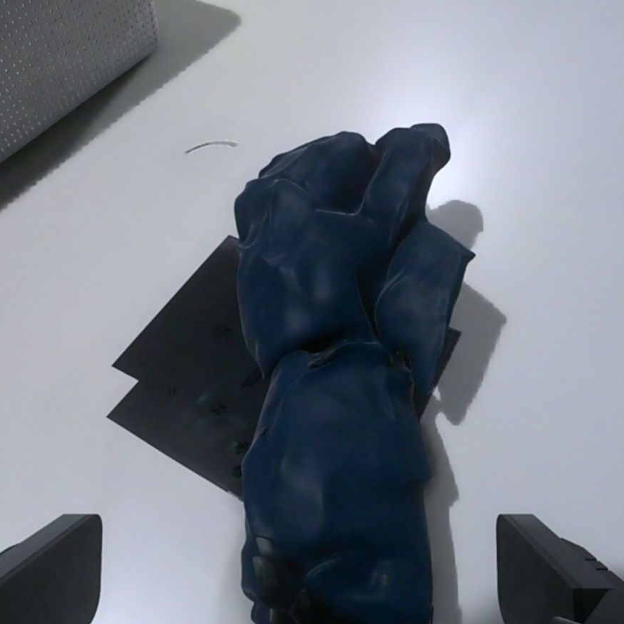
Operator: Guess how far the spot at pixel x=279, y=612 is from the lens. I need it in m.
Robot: Roughly 0.192 m.
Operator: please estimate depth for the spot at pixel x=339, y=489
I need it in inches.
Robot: Close to 7.2 in.
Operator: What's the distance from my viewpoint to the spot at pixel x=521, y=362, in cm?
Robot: Around 27.2 cm.
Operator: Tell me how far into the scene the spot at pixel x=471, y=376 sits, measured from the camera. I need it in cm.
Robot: Roughly 26.8 cm.
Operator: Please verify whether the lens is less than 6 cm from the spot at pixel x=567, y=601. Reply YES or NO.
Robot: NO
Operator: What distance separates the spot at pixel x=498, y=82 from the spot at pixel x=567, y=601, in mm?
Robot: It comes to 413 mm.
